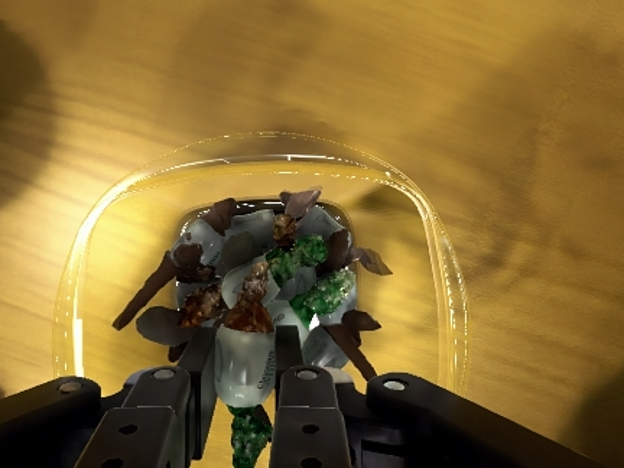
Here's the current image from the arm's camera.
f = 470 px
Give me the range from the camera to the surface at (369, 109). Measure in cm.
20.3
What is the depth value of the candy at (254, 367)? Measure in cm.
14.0
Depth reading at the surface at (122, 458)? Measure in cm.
6.9
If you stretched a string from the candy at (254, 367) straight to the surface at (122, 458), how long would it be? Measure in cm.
7.3
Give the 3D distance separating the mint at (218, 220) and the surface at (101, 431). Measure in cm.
11.0
